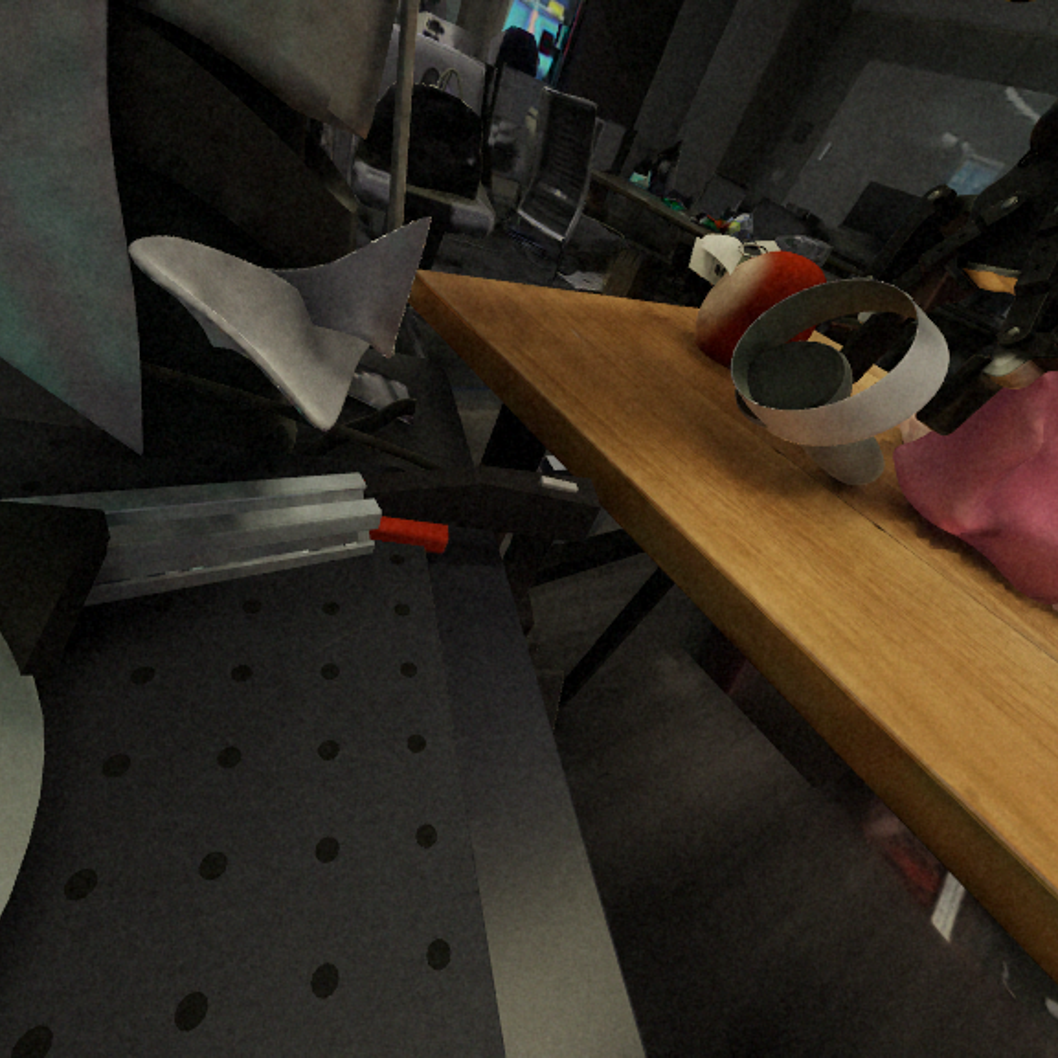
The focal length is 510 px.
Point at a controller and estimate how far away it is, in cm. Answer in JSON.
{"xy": [776, 375], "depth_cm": 26.6}
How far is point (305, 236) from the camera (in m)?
0.167
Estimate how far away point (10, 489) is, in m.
0.178
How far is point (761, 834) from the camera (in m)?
1.112
